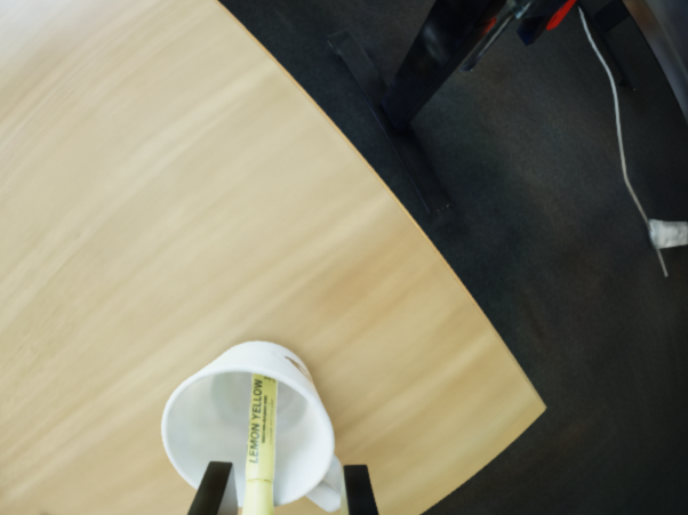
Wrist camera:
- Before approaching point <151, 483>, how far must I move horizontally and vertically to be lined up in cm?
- Roughly 13.2 centimeters to the left and 15.1 centimeters down.
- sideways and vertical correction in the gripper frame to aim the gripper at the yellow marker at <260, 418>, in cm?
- In the gripper's own frame, pointing the fingers straight at the yellow marker at <260, 418> calls for a shift of 2.3 centimeters to the left and 3.9 centimeters down.
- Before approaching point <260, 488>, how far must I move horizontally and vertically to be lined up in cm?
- Roughly 2.0 centimeters to the left and 6.5 centimeters down.
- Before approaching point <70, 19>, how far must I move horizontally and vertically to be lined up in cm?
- Roughly 22.7 centimeters to the left and 28.4 centimeters up.
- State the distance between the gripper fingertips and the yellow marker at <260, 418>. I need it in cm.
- That's about 12.3 centimeters.
